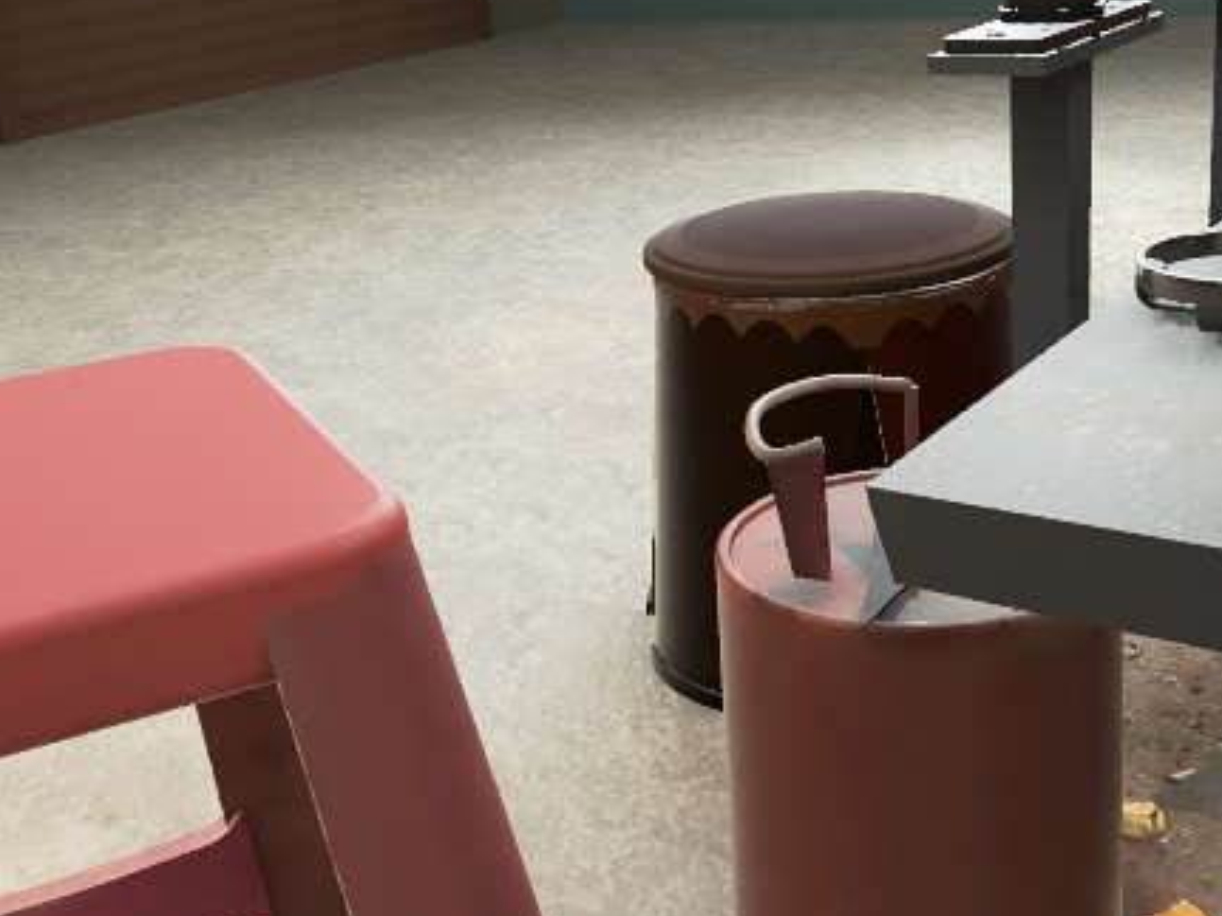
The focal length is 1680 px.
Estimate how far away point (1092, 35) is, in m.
1.11
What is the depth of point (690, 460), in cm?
141.3
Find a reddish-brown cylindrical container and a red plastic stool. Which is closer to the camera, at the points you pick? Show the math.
Reddish-brown cylindrical container: pixel (911, 741), depth ≈ 89.0 cm
Red plastic stool: pixel (355, 733), depth ≈ 60.7 cm
Comparison: 60.7 < 89.0
Closer to the camera: red plastic stool
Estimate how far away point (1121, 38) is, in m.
1.14
